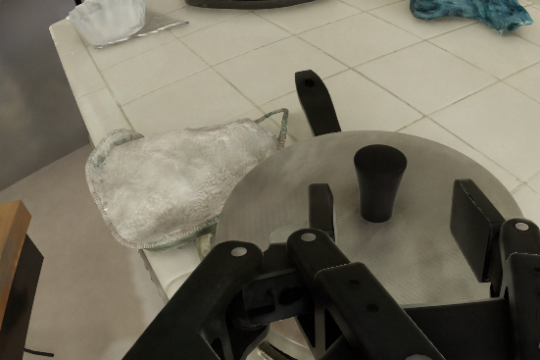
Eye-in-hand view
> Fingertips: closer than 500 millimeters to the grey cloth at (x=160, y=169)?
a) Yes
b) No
a
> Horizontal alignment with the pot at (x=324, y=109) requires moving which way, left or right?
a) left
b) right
a
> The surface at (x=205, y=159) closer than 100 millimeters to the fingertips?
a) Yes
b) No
b
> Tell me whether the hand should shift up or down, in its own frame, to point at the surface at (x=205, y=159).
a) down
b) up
a
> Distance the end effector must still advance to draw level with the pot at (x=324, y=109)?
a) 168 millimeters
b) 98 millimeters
a
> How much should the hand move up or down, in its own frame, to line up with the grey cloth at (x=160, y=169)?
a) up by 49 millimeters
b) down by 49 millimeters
b
